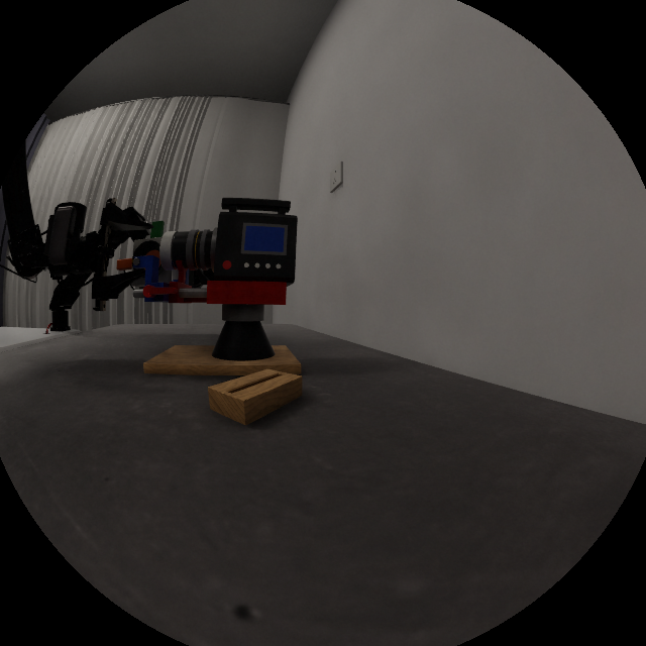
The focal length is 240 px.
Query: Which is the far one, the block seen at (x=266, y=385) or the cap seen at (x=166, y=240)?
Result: The cap sits farther back.
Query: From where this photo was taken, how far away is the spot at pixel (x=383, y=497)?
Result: Somewhere near 3 inches.
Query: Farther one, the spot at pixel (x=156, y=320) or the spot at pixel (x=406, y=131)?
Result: I think the spot at pixel (x=156, y=320).
